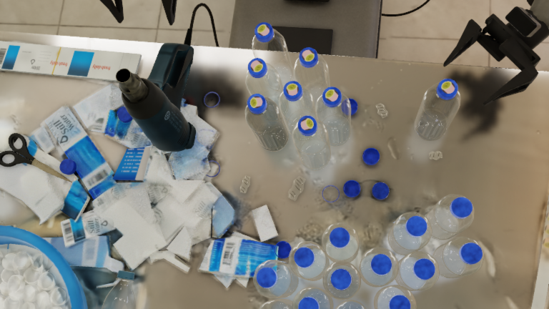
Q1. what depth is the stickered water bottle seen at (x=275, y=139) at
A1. 38.4 inches

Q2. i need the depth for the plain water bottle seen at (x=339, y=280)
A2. 31.2 inches

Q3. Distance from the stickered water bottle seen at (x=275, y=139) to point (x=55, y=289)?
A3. 17.7 inches

